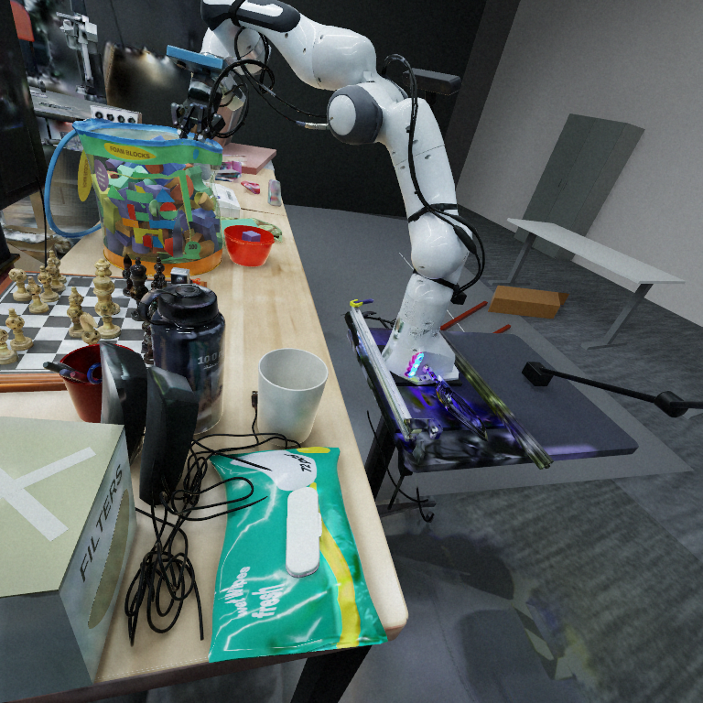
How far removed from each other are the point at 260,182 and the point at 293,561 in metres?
2.00

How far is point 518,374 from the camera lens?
3.804 ft

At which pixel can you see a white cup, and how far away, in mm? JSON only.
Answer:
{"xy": [291, 401], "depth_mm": 510}

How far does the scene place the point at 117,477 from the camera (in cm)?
34.3

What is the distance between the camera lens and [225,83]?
0.94 metres

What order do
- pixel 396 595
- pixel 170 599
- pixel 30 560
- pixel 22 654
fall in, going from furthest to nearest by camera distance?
pixel 396 595
pixel 170 599
pixel 22 654
pixel 30 560

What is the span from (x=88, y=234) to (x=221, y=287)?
43.9cm

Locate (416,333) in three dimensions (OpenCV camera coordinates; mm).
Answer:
(159, -44, 931)

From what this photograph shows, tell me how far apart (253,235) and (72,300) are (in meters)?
0.55

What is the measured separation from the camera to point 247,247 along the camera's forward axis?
103.0 cm

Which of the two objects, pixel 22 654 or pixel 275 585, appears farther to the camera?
pixel 275 585

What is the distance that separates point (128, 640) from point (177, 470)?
6.09 inches

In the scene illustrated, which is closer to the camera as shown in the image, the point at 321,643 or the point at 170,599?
the point at 321,643

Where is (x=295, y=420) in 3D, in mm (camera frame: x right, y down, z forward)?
(-80, 98, 535)

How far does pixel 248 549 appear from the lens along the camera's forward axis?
0.41 metres

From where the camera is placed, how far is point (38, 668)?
28.3 centimetres

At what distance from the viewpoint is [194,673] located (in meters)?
0.35

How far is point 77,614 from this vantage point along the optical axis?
27.2cm
